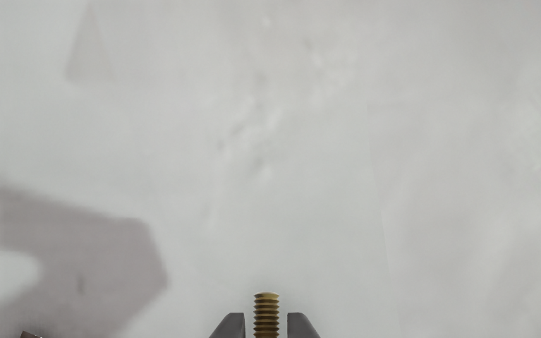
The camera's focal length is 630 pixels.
**Question:** When you look at this picture and think about how far things are from the camera, which would you say is nearer, the spot at pixel (13, 167) or the small brass screw @ (269, 326)? Answer in a sentence.
**Answer:** The small brass screw @ (269, 326) sits closer.

**Question:** depth of the spot at pixel (298, 95)
Tell me briefly.
**Answer:** 15 centimetres or so.

**Question:** How far away from the viewer does the spot at pixel (296, 192) sit? Tell me briefly.
**Answer:** Roughly 15 centimetres from the viewpoint.

**Question:** the depth at the spot at pixel (216, 228)? Tell me briefly.
**Answer:** Roughly 15 centimetres from the viewpoint.

